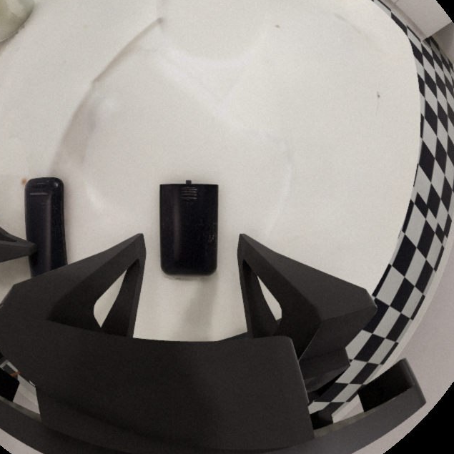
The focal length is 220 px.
What's the black battery cover's width? Tell me briefly. -> 37 millimetres or so.
How far from the camera would you say the black battery cover is? Tell me briefly. -> I'd estimate 127 millimetres.
wondering how long the black battery cover is
Tell me briefly. -> Looks like 61 millimetres.
